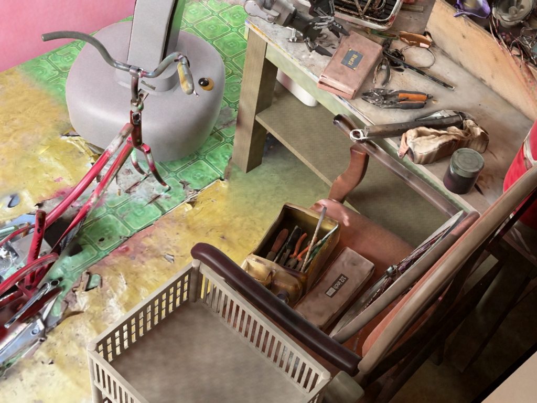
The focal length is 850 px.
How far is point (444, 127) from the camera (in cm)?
250.0
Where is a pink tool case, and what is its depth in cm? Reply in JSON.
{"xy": [340, 70], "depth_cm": 255.8}
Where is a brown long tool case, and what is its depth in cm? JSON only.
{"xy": [352, 274], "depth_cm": 242.9}
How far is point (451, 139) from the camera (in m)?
2.396
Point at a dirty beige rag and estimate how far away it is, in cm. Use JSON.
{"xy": [473, 137], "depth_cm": 242.5}
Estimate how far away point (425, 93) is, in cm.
258.1
